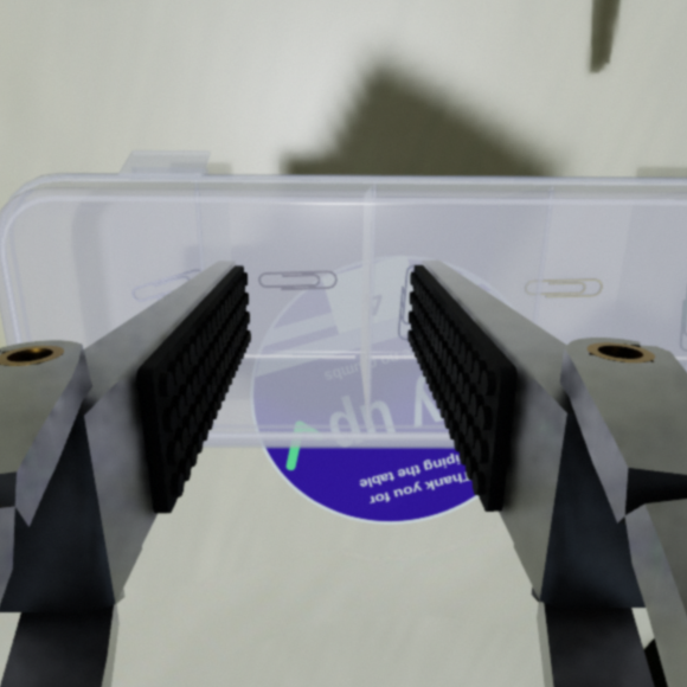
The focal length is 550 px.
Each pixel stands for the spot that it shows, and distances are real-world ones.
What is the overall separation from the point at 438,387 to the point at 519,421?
3.7 cm

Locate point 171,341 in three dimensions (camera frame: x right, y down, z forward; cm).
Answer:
(-2.4, 0.0, 7.6)

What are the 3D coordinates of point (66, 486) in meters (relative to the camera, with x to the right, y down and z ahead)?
(-0.026, 0.014, 0.052)

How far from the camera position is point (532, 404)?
2.40 inches

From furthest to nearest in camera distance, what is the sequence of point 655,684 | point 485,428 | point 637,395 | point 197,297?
1. point 655,684
2. point 197,297
3. point 485,428
4. point 637,395

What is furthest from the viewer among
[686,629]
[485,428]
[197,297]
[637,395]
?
[197,297]

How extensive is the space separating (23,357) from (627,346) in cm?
6.0

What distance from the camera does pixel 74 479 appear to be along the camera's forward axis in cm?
5.2

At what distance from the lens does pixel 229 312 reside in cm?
11.4

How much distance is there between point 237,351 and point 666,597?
10.3cm

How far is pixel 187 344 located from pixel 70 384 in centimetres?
3.2

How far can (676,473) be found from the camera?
0.109ft

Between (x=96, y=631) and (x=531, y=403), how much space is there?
0.05 metres

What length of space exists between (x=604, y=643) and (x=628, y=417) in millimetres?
28

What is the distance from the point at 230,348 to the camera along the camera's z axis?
11.0 cm

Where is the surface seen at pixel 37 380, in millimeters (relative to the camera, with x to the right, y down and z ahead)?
(-26, 3, 47)

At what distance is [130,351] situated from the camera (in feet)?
0.23

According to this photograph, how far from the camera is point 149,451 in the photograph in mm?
68

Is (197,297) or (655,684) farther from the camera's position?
(655,684)

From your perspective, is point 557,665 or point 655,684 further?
point 655,684

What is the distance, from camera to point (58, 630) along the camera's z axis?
0.06 meters

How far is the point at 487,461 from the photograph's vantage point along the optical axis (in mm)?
71
